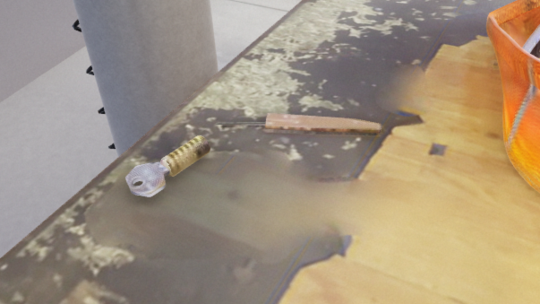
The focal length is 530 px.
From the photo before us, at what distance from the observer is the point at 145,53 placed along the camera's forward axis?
67.2 centimetres

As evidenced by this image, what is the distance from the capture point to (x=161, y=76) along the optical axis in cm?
69.8

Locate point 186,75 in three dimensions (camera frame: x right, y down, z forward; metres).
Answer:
(-0.113, -0.103, 0.715)

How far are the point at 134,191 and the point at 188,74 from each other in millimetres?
447

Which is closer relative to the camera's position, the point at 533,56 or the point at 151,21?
the point at 533,56

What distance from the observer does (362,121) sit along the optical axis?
1.098ft

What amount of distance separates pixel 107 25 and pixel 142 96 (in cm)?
10.6

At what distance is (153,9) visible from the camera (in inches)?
25.15

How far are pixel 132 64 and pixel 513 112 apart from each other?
19.67 inches

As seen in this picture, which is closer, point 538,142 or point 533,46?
point 538,142

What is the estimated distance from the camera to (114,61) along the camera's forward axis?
0.685 metres

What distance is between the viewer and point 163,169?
0.302 metres

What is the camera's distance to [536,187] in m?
0.283

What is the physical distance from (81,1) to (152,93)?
0.144 meters

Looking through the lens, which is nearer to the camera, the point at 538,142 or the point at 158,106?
the point at 538,142

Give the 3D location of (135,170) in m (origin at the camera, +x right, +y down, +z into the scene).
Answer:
(-0.076, 0.011, 0.302)

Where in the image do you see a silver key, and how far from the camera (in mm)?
(153,181), 294 mm

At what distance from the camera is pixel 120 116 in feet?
2.458
